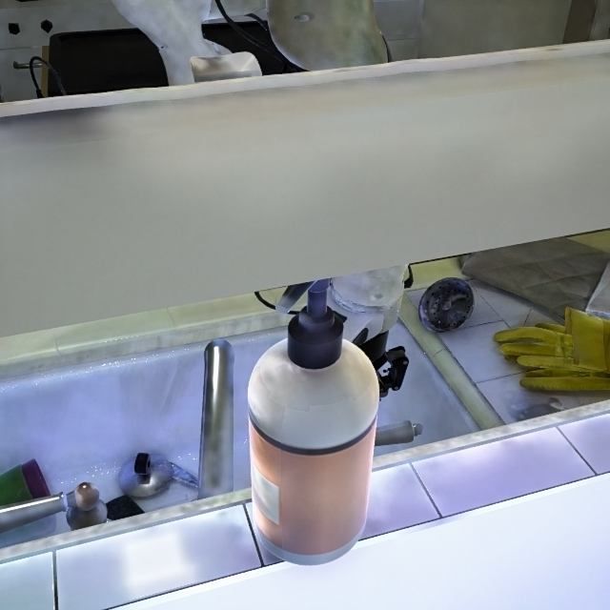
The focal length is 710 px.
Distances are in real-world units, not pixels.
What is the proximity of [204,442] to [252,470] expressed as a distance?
0.753 feet

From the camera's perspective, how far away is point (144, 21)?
3.224ft

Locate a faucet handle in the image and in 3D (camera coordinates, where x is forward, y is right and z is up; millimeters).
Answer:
(20,511), at (512, -205, -149)

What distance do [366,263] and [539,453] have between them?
0.898 ft

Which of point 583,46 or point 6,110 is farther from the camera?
point 583,46

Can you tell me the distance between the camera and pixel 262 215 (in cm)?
22.9

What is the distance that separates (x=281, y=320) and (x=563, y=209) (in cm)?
78.9

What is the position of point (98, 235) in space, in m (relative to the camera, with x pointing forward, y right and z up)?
(0.215, -0.063, 0.021)

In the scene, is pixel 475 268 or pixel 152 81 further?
pixel 152 81

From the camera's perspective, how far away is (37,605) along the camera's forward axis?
1.218ft

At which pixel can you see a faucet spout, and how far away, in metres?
[218, 396], 0.621 metres

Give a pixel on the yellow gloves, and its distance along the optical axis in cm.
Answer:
(586, 338), 94.8 cm

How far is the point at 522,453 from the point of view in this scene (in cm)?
46.5

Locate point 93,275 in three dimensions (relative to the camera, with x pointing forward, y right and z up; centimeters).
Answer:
(22.2, -6.6, 0.9)

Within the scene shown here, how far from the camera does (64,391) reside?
0.964 m

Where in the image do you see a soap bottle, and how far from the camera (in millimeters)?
[327,506], 360 millimeters

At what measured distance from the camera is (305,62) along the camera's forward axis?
0.734 metres

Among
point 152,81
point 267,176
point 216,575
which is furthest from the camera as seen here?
point 152,81

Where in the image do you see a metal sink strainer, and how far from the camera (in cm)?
(455, 297), 102.1 cm

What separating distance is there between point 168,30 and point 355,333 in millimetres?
519

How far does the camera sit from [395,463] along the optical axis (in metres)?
0.457

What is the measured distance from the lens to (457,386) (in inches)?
36.82
